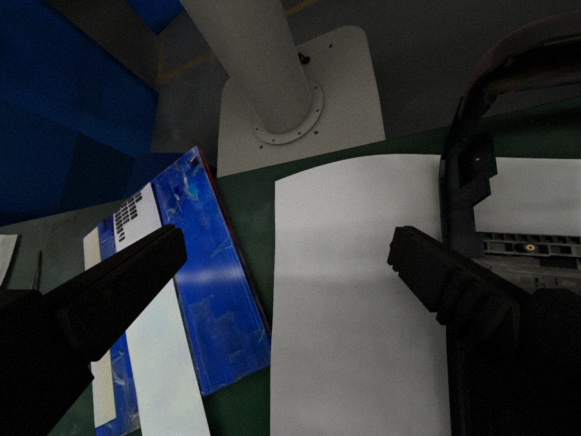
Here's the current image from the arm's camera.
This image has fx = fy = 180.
how far away is the flat blue rectangle at (221, 272) from the camera in this shot
(in centimeters) No need to be exact.
15 cm.
how far away is the surface at (351, 285) from the camera in this shot
(in centimeters) No need to be exact.
11 cm.
how far away is the surface at (391, 111) from the camera in this shot
(in centimeters) No need to be exact.
80 cm.
how far away is the surface at (245, 319) from the camera in this shot
(in centimeters) No need to be exact.
13 cm.
how far away is the surface at (315, 145) from the camera in this shot
(in centimeters) No need to be exact.
54 cm.
